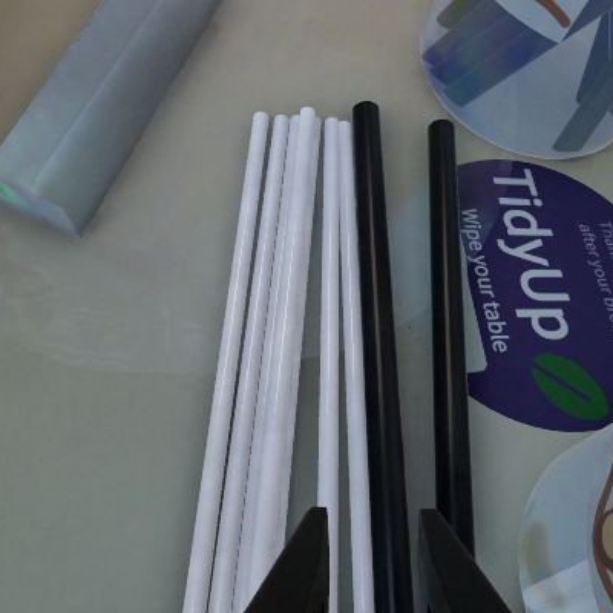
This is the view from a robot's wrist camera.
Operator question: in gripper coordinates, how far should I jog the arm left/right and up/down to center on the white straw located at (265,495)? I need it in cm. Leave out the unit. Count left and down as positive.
2.7, 3.7

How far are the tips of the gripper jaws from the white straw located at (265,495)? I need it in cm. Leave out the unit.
6.6

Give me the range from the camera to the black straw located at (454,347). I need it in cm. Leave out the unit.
19.7

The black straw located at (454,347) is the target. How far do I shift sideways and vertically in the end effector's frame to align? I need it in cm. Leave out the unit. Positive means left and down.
-3.0, 1.4

